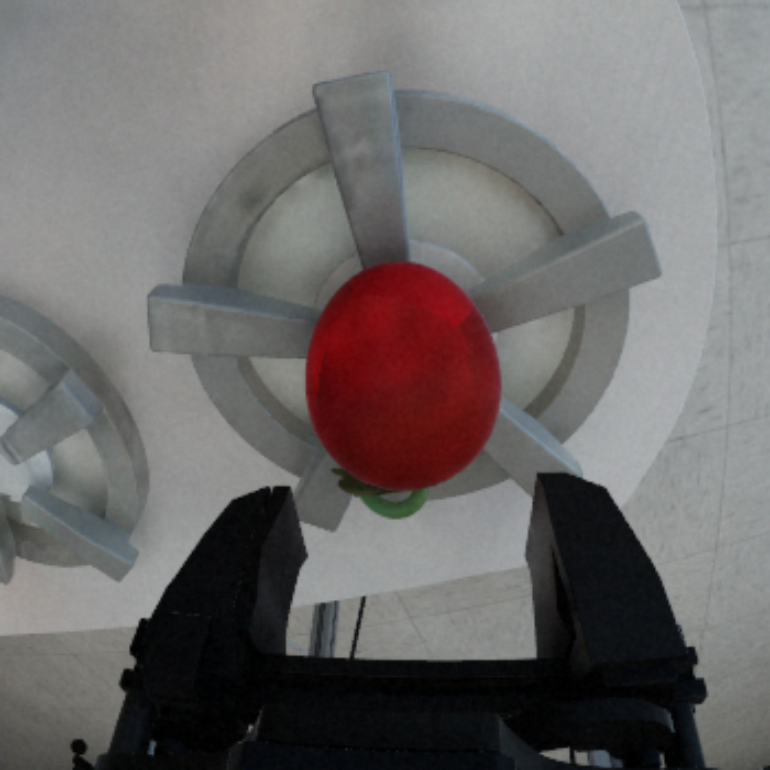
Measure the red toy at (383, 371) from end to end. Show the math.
True size ≈ 4.7 cm
Opposite edges: (323, 311), (472, 460)
Apparent size = √((472 − 323)² + (460 − 311)²) = 211 px
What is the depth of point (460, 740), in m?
0.051
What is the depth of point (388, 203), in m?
0.127
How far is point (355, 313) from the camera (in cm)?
11.7
